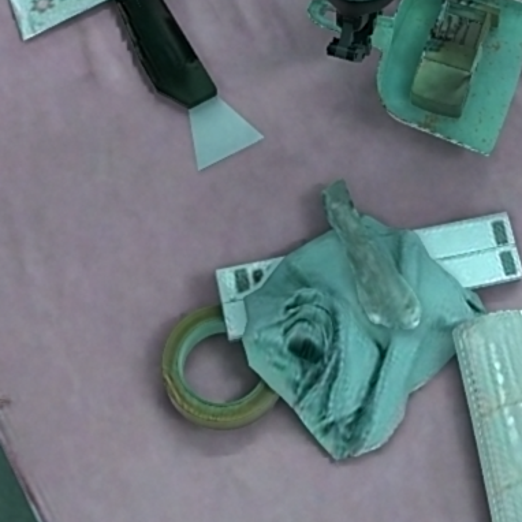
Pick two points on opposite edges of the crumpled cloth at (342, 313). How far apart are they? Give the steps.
True size ≈ 16.8 cm
Edge pixels: (285, 256), (417, 388)
Size in the image = √((417 - 285)² + (388 - 256)²) = 187 px
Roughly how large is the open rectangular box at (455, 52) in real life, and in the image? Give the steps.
True size ≈ 11.0 cm
Edge pixels: (434, 113), (473, 1)
Size in the image = √((473 - 434)² + (113 - 1)²) = 119 px
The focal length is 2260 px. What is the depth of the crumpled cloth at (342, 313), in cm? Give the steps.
Depth = focal length × true size / size in the image = 2260 × 16.8 / 187 = 203.0 cm
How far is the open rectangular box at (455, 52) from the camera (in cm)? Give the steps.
Depth = focal length × true size / size in the image = 2260 × 11.0 / 119 = 208.9 cm
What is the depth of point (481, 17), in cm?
209.3
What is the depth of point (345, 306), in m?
2.009
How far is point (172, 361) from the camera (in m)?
2.001
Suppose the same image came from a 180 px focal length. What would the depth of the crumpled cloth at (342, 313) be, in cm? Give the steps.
Depth = focal length × true size / size in the image = 180 × 16.8 / 187 = 16.2 cm
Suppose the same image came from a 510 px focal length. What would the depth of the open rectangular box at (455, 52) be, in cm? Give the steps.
Depth = focal length × true size / size in the image = 510 × 11.0 / 119 = 47.1 cm
